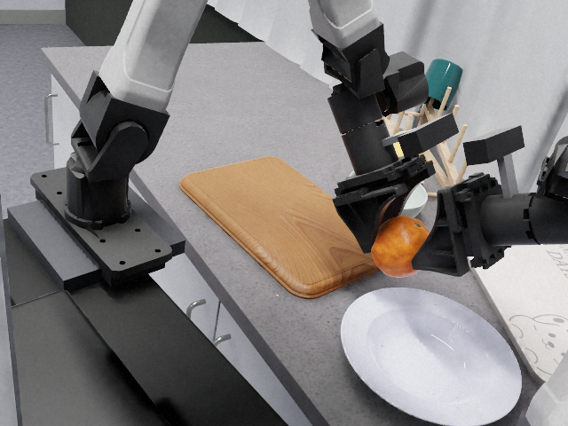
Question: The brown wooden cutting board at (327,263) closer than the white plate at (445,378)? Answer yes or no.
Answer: no

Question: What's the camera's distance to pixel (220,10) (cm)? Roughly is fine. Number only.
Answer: 190

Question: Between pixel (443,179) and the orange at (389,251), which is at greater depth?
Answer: pixel (443,179)

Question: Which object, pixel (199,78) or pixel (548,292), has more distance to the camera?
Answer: pixel (199,78)

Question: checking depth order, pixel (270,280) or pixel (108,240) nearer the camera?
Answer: pixel (108,240)

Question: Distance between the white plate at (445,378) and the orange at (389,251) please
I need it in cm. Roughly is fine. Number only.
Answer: 17

